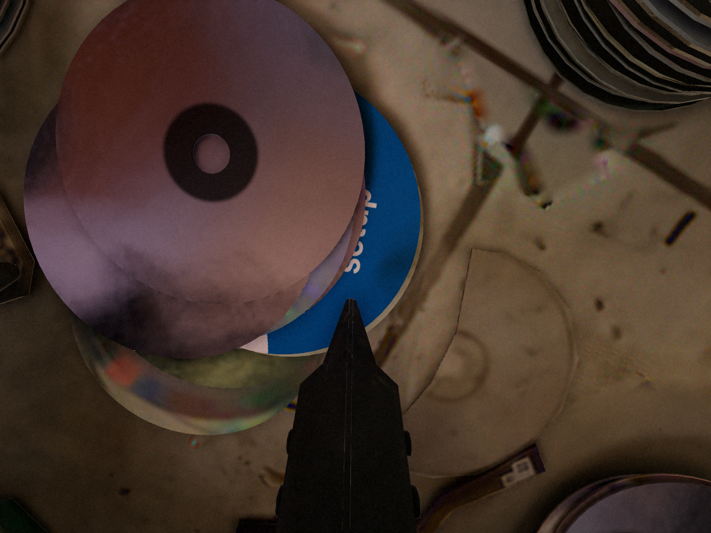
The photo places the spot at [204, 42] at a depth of 8.9 cm.
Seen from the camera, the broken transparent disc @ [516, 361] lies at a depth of 11.5 cm.
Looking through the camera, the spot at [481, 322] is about 11.3 cm away.
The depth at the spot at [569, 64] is 9.6 cm.
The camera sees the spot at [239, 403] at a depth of 11.8 cm.
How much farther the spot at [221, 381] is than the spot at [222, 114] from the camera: 2.2 cm.
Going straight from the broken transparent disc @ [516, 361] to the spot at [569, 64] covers 12.8 cm.
